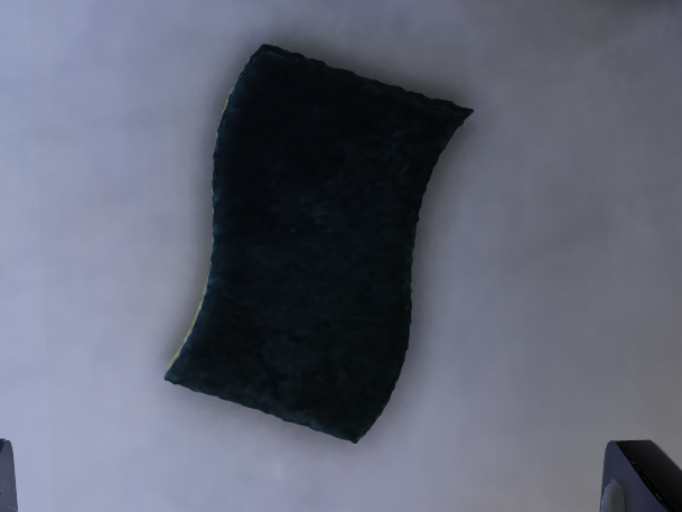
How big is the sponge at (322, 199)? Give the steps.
Physical span ~ 11.1 cm
Edge pixels: (264, 413), (357, 75)
Span in pixels = sqrt((357 - 264)**2 + (413 - 75)**2) = 351 px
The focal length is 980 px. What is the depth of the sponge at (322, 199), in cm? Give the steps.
Distance = focal length * physical span / span in pixels = 980 * 11.1 / 351 = 31.0 cm
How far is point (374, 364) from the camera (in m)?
0.31
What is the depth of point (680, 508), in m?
0.12
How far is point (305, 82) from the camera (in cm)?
29.6
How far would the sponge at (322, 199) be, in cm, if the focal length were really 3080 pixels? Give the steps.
Distance = focal length * physical span / span in pixels = 3080 * 11.1 / 351 = 97.4 cm
